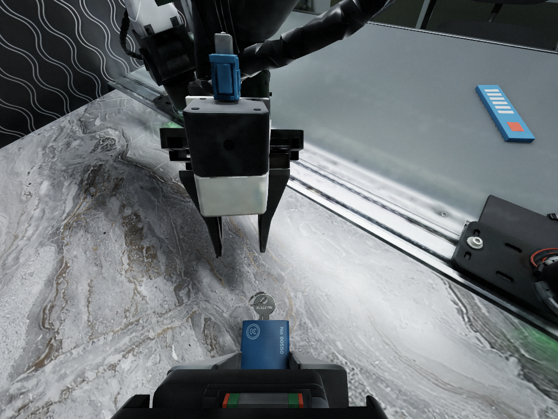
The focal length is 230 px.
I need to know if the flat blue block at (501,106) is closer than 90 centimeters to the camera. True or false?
true
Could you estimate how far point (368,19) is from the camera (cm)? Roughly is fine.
It's 8 centimeters away.
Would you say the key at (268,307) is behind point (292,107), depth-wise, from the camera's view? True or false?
false
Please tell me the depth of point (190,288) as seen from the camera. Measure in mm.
Roughly 270 millimeters from the viewpoint.
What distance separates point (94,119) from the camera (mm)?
Looks like 496 millimeters.
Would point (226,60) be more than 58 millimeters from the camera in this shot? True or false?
true
